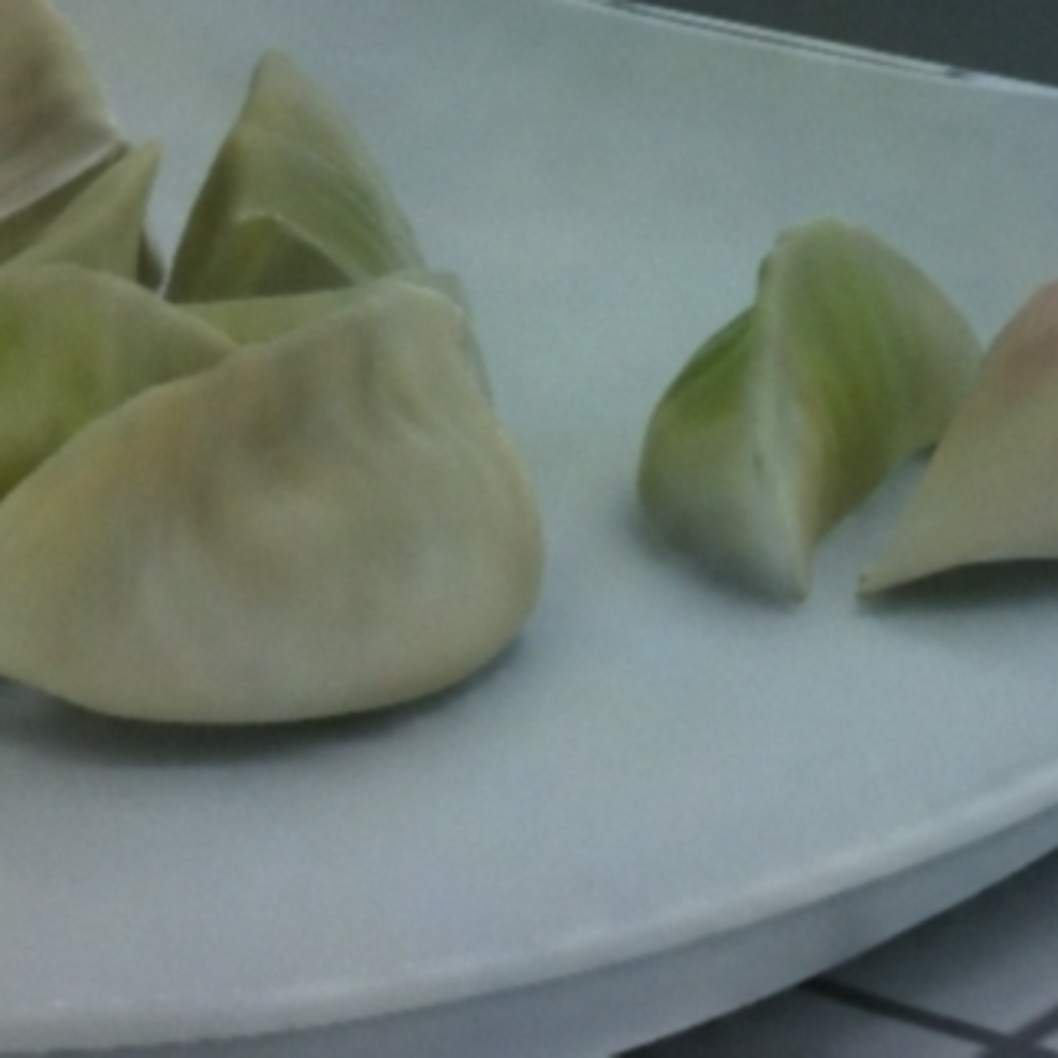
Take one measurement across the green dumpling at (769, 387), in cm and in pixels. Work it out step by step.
Real span ≈ 2.0 cm
Opposite edges: (705, 340), (887, 474)
Span in pixels = √((887 − 705)² + (474 − 340)²) = 226 px
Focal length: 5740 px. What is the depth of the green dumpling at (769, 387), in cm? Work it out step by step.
Depth = focal length × real span / span in pixels = 5740 × 2.0 / 226 = 50.8 cm
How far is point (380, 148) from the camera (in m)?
0.59
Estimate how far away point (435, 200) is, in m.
0.58
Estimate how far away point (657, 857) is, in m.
0.43
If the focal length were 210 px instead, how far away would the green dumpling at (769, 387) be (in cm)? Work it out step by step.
Depth = focal length × real span / span in pixels = 210 × 2.0 / 226 = 1.9 cm
